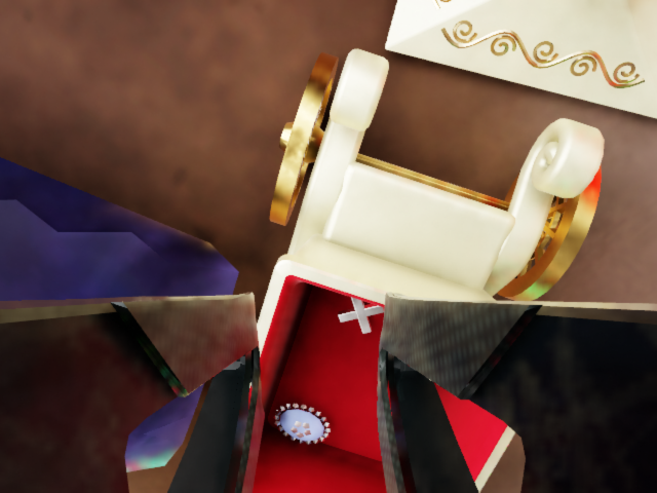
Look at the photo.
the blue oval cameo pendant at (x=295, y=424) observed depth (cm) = 16.6
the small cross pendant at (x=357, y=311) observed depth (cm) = 15.2
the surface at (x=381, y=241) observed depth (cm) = 14.4
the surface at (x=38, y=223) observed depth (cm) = 13.9
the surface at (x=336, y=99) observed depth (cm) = 12.1
